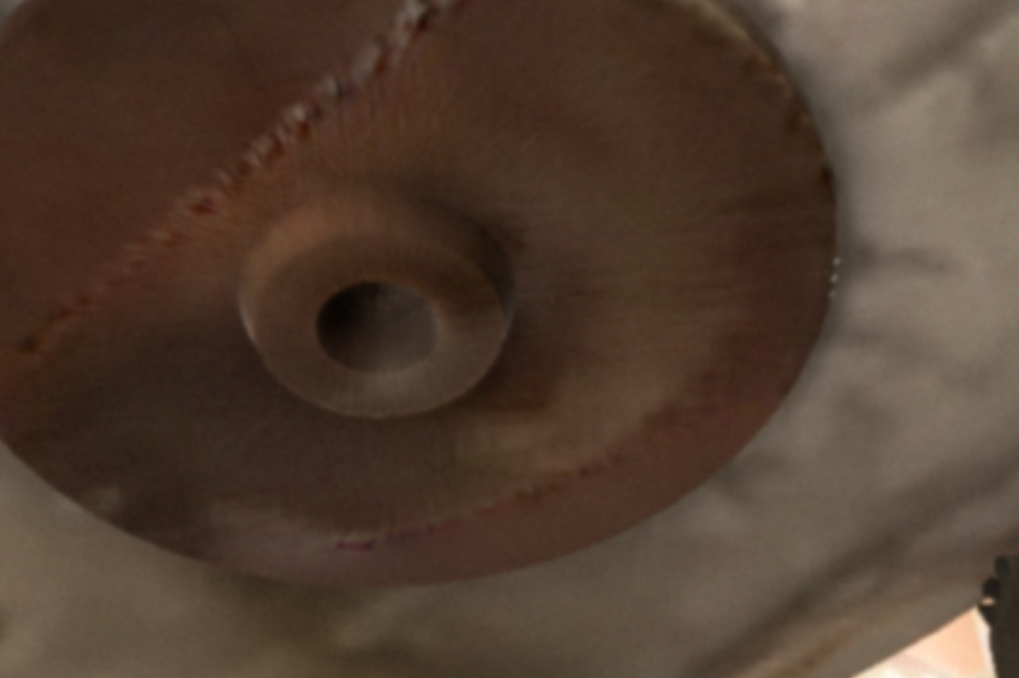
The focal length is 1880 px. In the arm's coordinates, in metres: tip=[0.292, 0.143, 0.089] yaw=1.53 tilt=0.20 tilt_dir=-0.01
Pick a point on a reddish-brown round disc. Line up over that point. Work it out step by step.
Reddish-brown round disc: at (166, 224)
Where the gripper would land: (431, 288)
Offset right in the picture ≈ -0.017 m
Offset up in the picture ≈ 0.007 m
Picture right, in the arm's axes = (cos(yaw), sin(yaw)) = (cos(1.53), sin(1.53)) = (0.041, 0.999)
Picture up, in the arm's axes = (-sin(yaw), cos(yaw)) = (-0.999, 0.041)
Move = offset right · picture right + offset up · picture up = -0.017 · (0.041, 0.999) + 0.007 · (-0.999, 0.041) = (-0.008, -0.017) m
Target = tip + move = (0.292, 0.143) + (-0.008, -0.017) = (0.284, 0.126) m
Length of the move = √((-0.008)² + (-0.017)²) = 0.019 m
Lined up before moving (within 0.02 m)? 0.019 < 0.02, so yes
